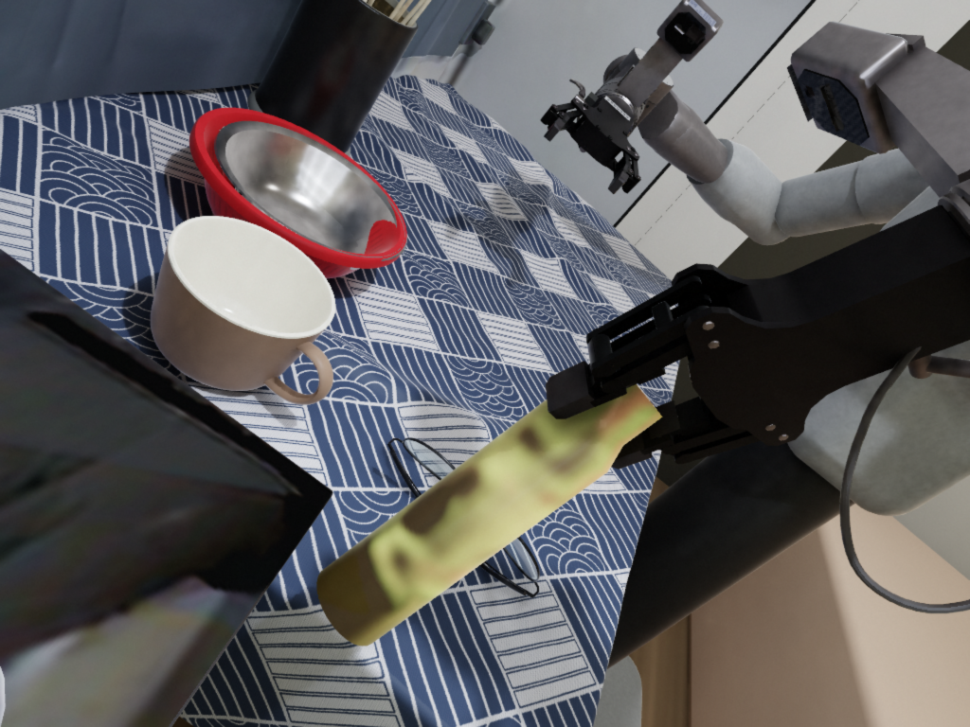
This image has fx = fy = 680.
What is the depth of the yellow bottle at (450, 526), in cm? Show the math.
Real span ≈ 16.4 cm
Edge pixels: (326, 617), (641, 389)
Apparent span = √((641 - 326)² + (617 - 389)²) = 389 px
Depth = focal length × real span / apparent span = 680 × 16.4 / 389 = 28.7 cm
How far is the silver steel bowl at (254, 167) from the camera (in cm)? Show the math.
Real span ≈ 15.2 cm
Edge pixels: (218, 131), (371, 227)
Apparent span = √((371 - 218)² + (227 - 131)²) = 181 px
Depth = focal length × real span / apparent span = 680 × 15.2 / 181 = 57.1 cm
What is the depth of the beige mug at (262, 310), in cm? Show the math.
Real span ≈ 9.9 cm
Edge pixels: (155, 289), (329, 324)
Apparent span = √((329 - 155)² + (324 - 289)²) = 177 px
Depth = focal length × real span / apparent span = 680 × 9.9 / 177 = 38.0 cm
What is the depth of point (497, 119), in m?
1.486
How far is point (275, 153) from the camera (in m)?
0.603
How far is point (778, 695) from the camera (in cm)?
141.0
